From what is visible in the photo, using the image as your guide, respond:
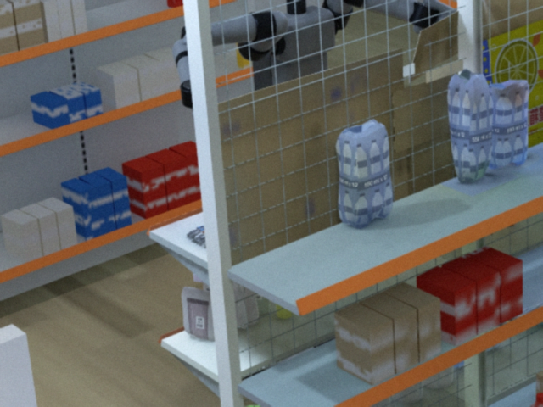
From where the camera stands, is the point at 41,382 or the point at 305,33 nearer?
the point at 305,33

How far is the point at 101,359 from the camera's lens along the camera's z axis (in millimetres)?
5412

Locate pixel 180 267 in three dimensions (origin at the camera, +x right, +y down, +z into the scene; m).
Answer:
(-0.359, 0.252, 6.042)

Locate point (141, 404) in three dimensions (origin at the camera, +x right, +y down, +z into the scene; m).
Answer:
(-0.434, 0.668, 5.114)

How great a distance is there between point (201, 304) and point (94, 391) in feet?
3.673

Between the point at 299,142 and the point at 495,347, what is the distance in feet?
4.651

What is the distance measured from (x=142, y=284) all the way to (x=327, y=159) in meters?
2.031

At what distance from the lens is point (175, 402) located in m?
5.110

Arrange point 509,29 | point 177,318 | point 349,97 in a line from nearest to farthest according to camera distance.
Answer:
point 349,97, point 509,29, point 177,318

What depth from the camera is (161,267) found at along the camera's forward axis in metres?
6.053

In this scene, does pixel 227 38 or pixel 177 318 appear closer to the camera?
pixel 227 38

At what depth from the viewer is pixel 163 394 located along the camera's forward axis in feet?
16.930

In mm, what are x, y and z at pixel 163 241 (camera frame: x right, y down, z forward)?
(-290, 101, 4115)

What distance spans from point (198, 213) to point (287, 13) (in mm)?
782

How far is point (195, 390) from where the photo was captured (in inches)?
203.59

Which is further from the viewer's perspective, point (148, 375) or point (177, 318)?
point (177, 318)

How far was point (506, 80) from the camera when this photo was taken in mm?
4424

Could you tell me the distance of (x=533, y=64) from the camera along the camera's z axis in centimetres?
447.9

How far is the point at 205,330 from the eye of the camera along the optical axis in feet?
13.949

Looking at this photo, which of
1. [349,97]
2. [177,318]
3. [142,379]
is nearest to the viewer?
[349,97]

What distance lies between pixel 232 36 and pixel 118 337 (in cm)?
153.5

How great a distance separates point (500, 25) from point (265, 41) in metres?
0.690

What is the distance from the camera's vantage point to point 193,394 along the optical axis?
16.887 feet
